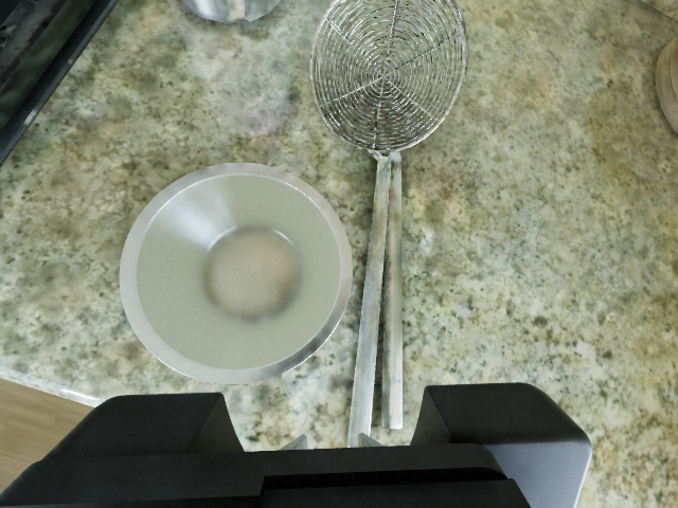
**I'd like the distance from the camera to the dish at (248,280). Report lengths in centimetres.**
Around 21.9 centimetres.

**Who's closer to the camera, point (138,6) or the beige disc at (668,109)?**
That's point (138,6).

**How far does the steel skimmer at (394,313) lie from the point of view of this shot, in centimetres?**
The camera is 22.7 centimetres from the steel skimmer at (394,313).

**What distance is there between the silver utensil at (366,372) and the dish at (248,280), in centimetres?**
It comes to 11.7 centimetres.

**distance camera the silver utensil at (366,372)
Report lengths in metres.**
It's roughly 0.214 metres from the lens.

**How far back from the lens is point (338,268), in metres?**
Its depth is about 0.188 metres.

